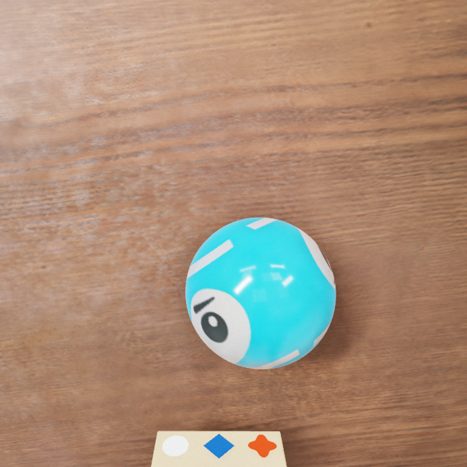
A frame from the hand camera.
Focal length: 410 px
Q: Measure the width of the blue ball from the image. Tell me briefly.
A: The width across the blue ball works out to 5.5 centimeters.
